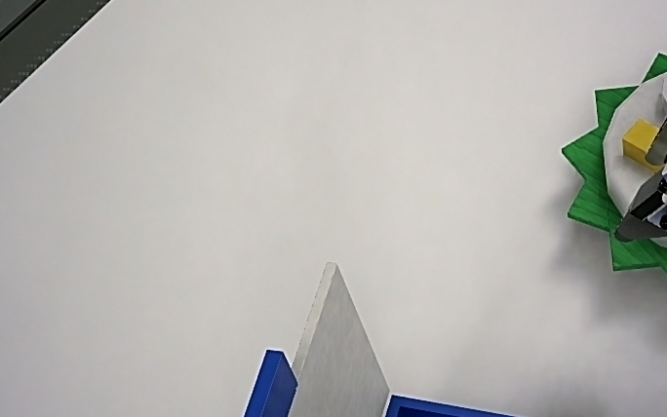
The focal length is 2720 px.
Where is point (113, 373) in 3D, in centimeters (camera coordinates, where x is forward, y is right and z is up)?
(97.8, -7.9, -5.9)

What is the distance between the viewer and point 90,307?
996mm

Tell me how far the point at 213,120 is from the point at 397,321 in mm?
119

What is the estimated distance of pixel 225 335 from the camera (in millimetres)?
980

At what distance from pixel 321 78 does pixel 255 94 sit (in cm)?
2.6

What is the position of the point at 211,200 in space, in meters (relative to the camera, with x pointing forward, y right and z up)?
(1.016, -0.046, 0.003)

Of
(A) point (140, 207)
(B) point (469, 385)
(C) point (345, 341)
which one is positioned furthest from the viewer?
(A) point (140, 207)

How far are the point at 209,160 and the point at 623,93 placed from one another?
15.9 cm

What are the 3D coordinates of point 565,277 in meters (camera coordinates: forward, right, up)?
(0.975, 0.083, -0.025)

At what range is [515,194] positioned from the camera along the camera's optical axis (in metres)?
1.00

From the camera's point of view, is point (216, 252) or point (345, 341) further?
point (216, 252)

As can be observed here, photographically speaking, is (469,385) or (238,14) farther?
(238,14)

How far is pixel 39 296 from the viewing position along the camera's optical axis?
1.00 meters

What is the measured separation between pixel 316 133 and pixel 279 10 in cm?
6.3

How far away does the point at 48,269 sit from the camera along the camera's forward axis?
100.8 cm

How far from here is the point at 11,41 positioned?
63.06 inches

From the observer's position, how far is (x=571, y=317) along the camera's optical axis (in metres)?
0.96

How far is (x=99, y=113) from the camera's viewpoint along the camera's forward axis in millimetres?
1046

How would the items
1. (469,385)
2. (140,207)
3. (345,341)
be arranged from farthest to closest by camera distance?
(140,207) > (469,385) > (345,341)

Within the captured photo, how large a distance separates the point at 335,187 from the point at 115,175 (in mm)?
85

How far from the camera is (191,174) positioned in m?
1.02

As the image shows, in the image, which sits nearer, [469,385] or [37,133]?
[469,385]

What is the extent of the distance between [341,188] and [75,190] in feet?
0.33
